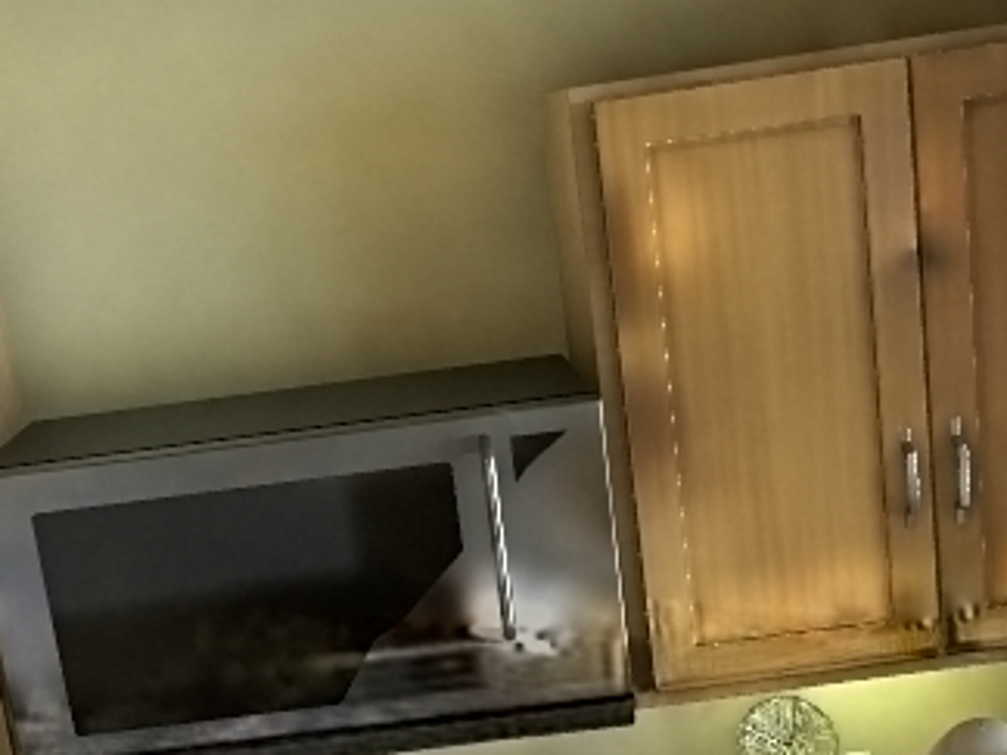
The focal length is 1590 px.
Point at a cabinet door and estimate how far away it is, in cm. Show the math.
Pixel: (778, 386)
Edges: (748, 80), (811, 674)
Apparent size = √((811 − 748)² + (674 − 80)²) = 597 px
True size ≈ 72.3 cm
Distance = focal length × true size ÷ apparent size = 1590 × 72.3 ÷ 597 = 192.6 cm
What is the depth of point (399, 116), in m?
2.15
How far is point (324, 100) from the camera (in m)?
2.15
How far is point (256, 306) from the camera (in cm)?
221.7
